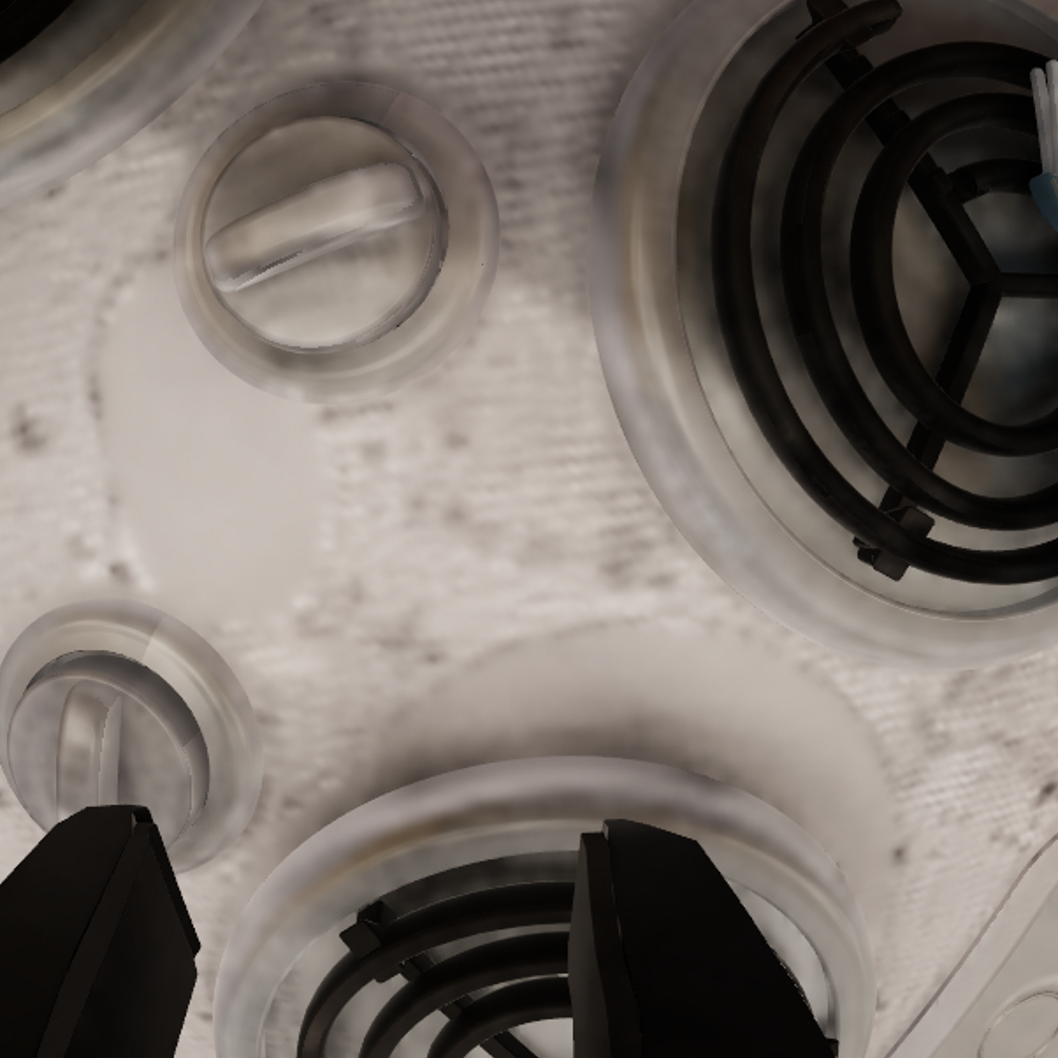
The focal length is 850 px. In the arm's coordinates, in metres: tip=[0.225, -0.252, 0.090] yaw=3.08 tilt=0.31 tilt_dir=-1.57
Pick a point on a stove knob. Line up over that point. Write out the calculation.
Stove knob: pixel (366, 215)
Spot straight below the gripper: (417, 709)
Gap right in the picture ≈ -0.005 m
Gap up in the picture ≈ 0.077 m
Picture right, in the arm's axes = (cos(yaw), sin(yaw)) = (cos(3.08), sin(3.08)) = (-0.998, 0.062)
Picture up, in the arm's axes = (-sin(yaw), cos(yaw)) = (-0.062, -0.998)
Move = gap right · picture right + gap up · picture up = -0.005 · (-0.998, 0.062) + 0.077 · (-0.062, -0.998) = (0.000, -0.077) m
New position = tip + move = (0.225, -0.252) + (0.000, -0.077) = (0.225, -0.329) m
Distance to move = √(0.000² + (-0.077)²) = 0.077 m
Lined up before the move (within 0.02 m)? 0.077 ≥ 0.02, so no
